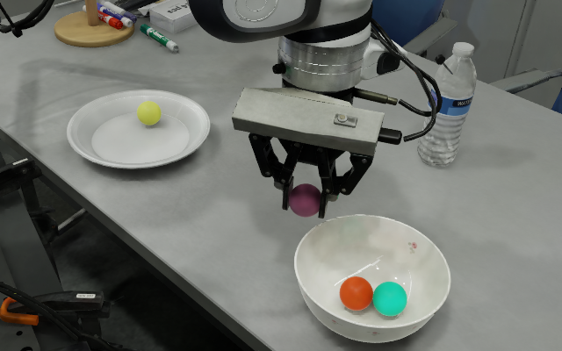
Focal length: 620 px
Input: Work out how much farther the red ball at <357, 293> lies from the camera than the surface at <342, 121> does. Don't use digits.
Output: One hundred seventy millimetres.
Input: Of the white plate at <107, 122> and the pink ball at <299, 202>, is the latter farther from the camera? (yes/no)
Output: No.
Input: Checking: how far is the surface at <357, 1> from my camera right now? Don't use digits.
Output: Five hundred forty-eight millimetres.
Input: Does the surface at <152, 94> lie beyond 2000 millimetres of the camera? (yes/no)
Output: No.
